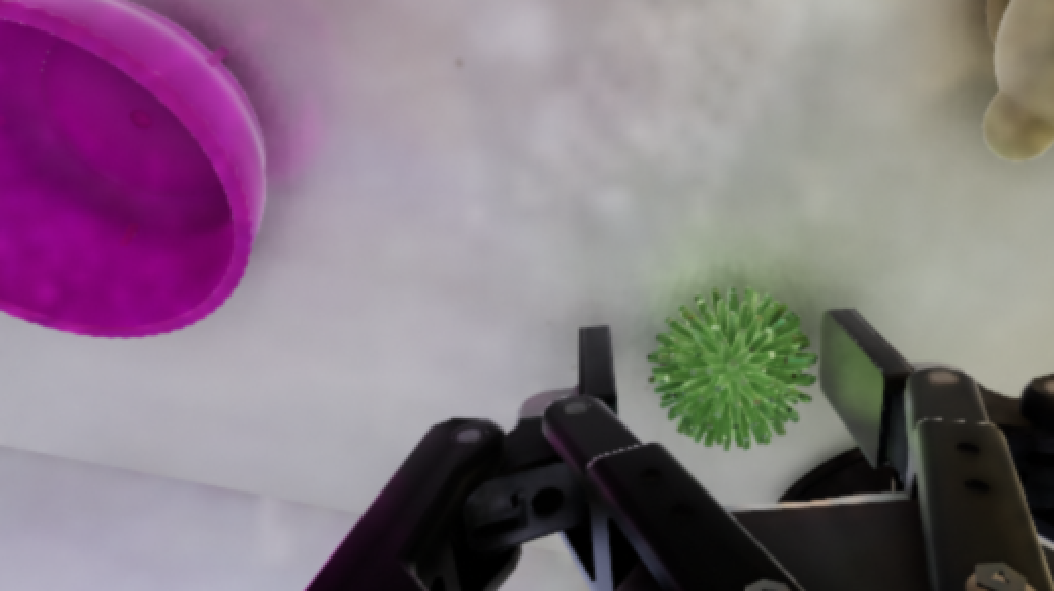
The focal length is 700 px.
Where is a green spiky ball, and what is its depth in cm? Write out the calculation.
Location: (748, 388)
Edges: (699, 294), (767, 444)
Size in the image = sqrt((767 - 699)^2 + (444 - 294)^2) = 165 px
Physical size: about 3.9 cm
Distance = focal length * physical size / size in the image = 700 * 3.9 / 165 = 16.5 cm
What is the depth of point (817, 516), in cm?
9.9
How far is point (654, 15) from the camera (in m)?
0.137
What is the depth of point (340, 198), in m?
0.155
